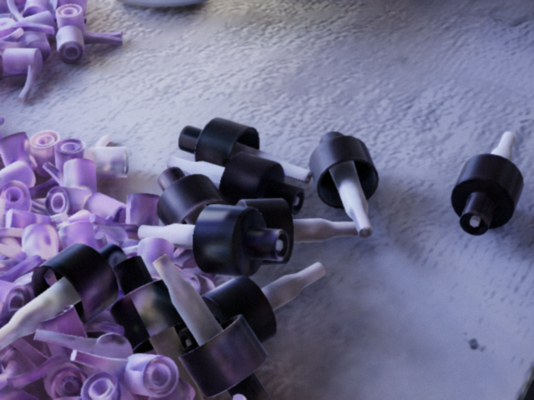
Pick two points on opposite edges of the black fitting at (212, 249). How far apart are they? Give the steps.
Physical size ≈ 3.0 cm
Opposite edges: (210, 274), (216, 204)
Size in the image = √((216 − 210)² + (274 − 204)²) = 70 px
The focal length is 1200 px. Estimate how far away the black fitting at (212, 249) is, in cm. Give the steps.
Distance = focal length × physical size / size in the image = 1200 × 3.0 / 70 = 51.4 cm
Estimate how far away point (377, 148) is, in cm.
62.5
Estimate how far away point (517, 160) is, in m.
0.611
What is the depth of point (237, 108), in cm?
65.9
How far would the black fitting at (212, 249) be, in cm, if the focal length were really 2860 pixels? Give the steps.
Distance = focal length × physical size / size in the image = 2860 × 3.0 / 70 = 122.6 cm
